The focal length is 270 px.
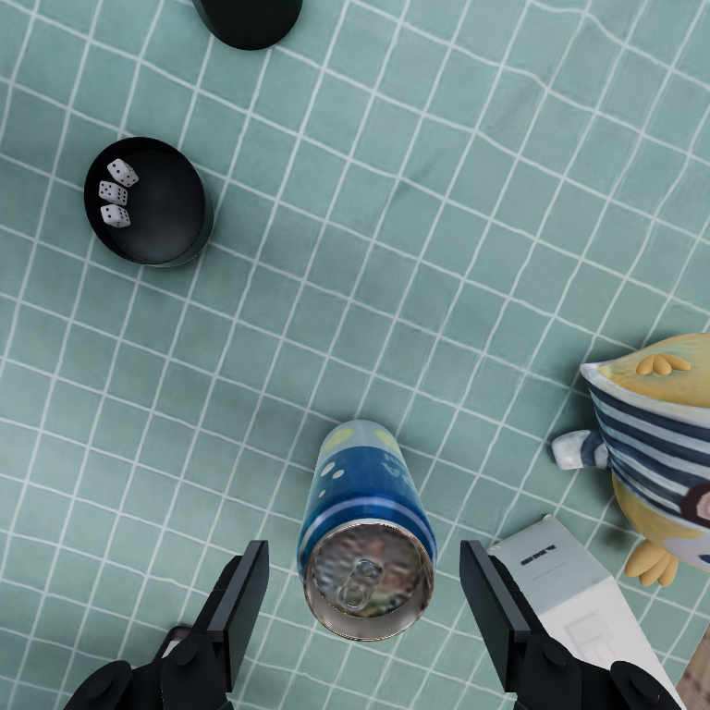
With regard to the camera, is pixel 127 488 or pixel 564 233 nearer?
pixel 564 233

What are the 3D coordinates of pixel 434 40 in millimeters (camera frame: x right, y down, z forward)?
(56, -221, 188)

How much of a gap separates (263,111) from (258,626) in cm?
42.0

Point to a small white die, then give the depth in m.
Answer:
(119,165), 0.180 m

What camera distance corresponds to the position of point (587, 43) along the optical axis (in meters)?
0.186

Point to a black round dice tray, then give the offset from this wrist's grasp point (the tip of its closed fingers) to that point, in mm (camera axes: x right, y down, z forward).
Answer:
(163,226), offset (-144, -183, 70)

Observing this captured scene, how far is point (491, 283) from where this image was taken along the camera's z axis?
8.14 inches

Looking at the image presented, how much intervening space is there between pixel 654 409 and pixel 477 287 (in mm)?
123

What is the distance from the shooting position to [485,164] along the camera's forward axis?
0.195 meters

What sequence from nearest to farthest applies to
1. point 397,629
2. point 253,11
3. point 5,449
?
point 397,629 < point 253,11 < point 5,449

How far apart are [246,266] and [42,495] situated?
256 millimetres

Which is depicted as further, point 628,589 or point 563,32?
point 628,589

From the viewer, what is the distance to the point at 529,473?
0.736 feet

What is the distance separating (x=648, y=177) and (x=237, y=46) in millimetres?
309

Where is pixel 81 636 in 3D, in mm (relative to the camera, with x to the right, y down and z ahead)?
(-243, 250, 238)

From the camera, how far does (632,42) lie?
0.620ft

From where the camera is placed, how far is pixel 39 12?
18.3 centimetres

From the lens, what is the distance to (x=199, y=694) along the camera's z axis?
66 mm

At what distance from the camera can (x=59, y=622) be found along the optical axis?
23.6 cm
